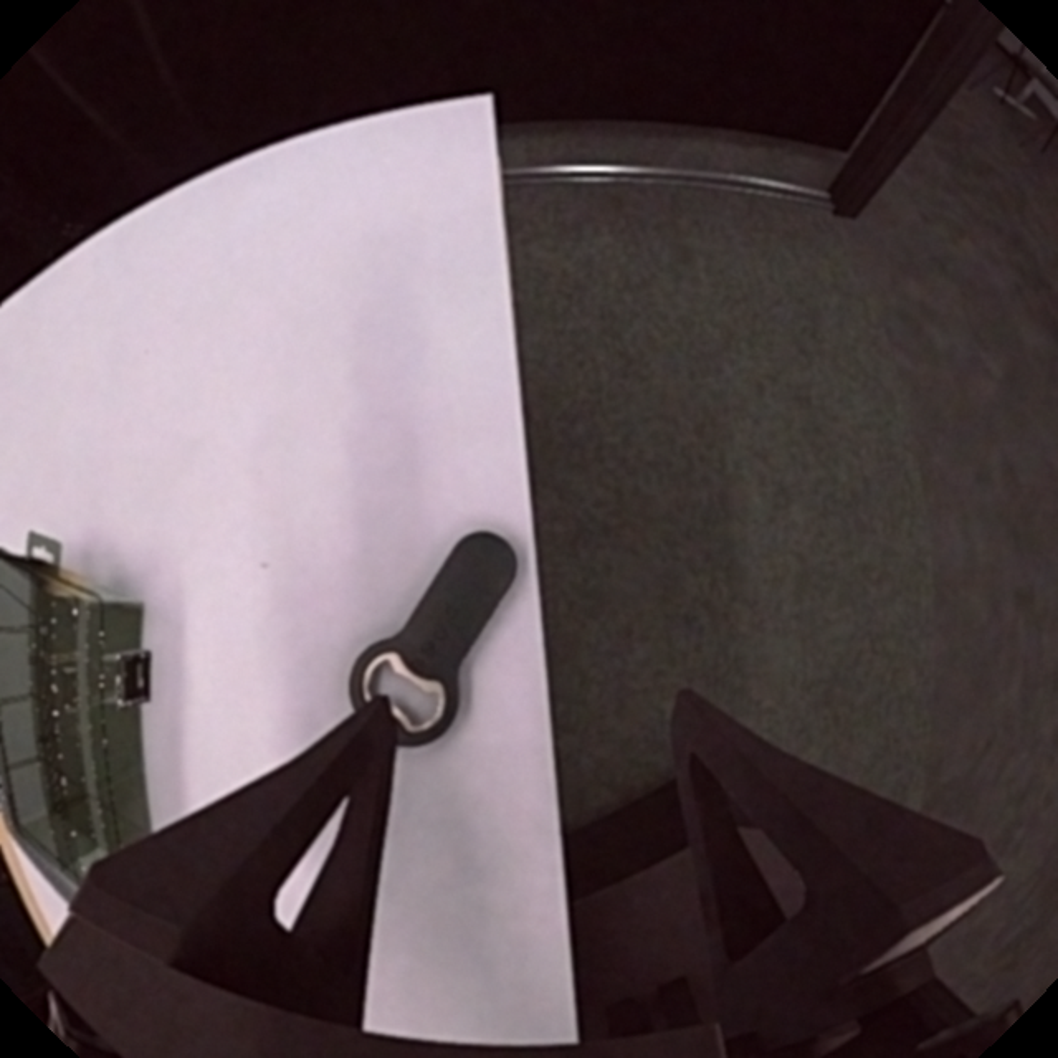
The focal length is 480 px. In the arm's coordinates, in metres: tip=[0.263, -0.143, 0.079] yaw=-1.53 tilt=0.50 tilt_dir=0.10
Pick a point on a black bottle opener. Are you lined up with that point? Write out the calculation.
Black bottle opener: at (440, 627)
Going straight down, the gripper lands at: (537, 657)
Offset right in the picture ≈ -0.035 m
Offset up in the picture ≈ 0.013 m
Picture right, in the arm's axes = (cos(yaw), sin(yaw)) = (cos(-1.53), sin(-1.53)) = (0.041, -0.999)
Picture up, in the arm's axes = (-sin(yaw), cos(yaw)) = (0.999, 0.041)
Move = offset right × picture right + offset up × picture up = -0.035 × (0.041, -0.999) + 0.013 × (0.999, 0.041) = (0.012, 0.035) m
New position = tip + move = (0.263, -0.143) + (0.012, 0.035) = (0.275, -0.108) m
Length of the move = √(0.012² + 0.035²) = 0.037 m
Lined up (within 0.02 m)? 0.037 ≥ 0.02, so no
